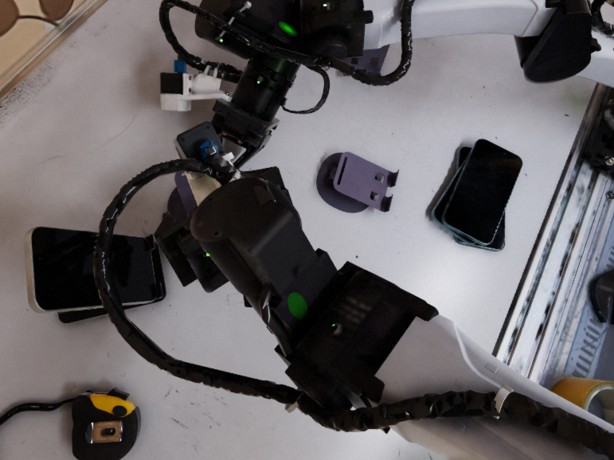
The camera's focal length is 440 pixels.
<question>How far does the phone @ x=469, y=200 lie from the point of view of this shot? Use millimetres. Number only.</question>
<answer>598</answer>
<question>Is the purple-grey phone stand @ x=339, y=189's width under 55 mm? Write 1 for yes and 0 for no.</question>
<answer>0</answer>
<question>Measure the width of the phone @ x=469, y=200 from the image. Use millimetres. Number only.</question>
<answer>72</answer>
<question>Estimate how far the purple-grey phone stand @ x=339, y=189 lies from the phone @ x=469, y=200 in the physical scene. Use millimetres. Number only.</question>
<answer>182</answer>
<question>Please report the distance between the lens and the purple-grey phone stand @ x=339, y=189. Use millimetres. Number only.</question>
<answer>566</answer>
